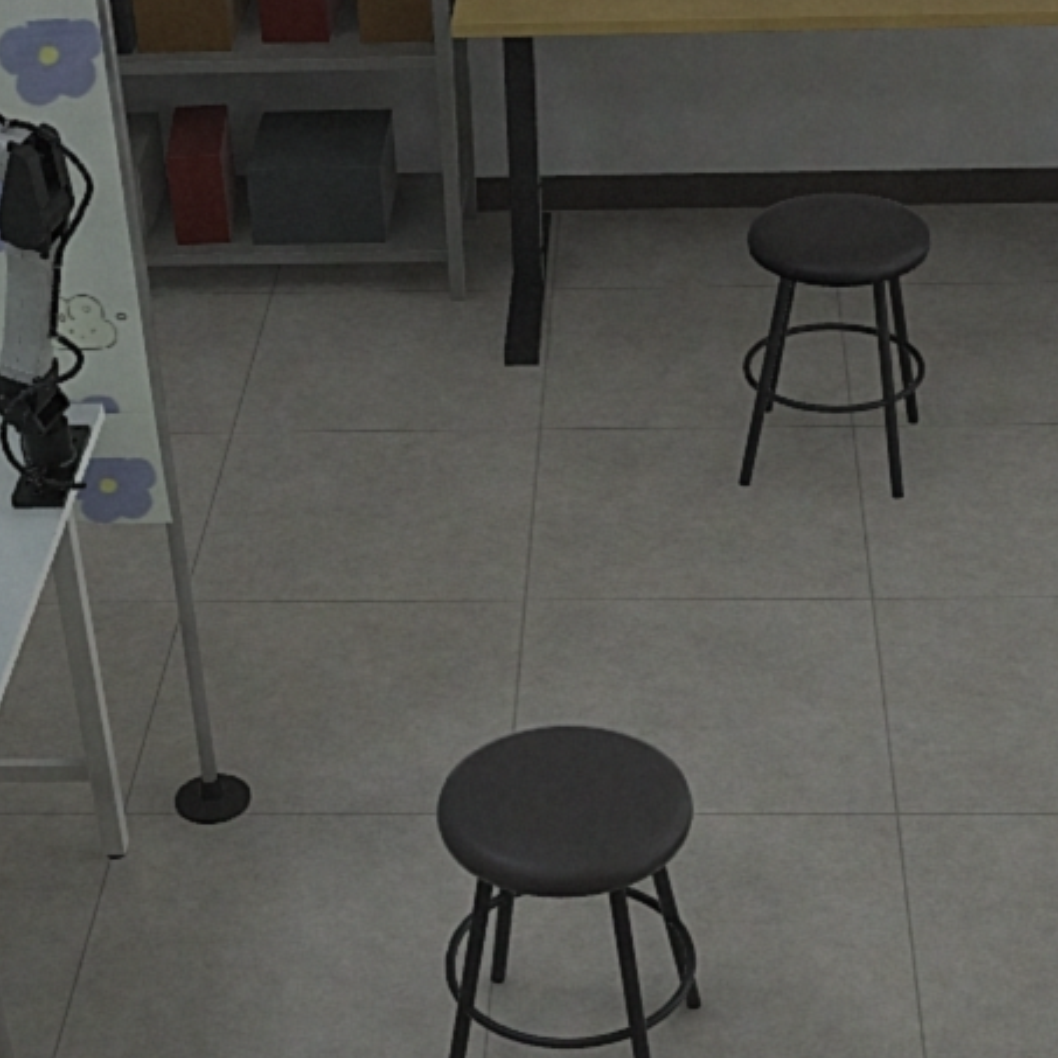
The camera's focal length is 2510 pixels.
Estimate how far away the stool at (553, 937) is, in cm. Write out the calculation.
True span ≈ 32.1 cm
Endpoints: (451, 938), (691, 937)
Apparent span = √((691 - 451)² + (938 - 937)²) = 240 px
Depth = focal length · true span / apparent span = 2510 · 32.1 / 240 = 335.7 cm
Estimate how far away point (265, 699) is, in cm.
416.1
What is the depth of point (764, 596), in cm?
434.7
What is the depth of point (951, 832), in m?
3.805
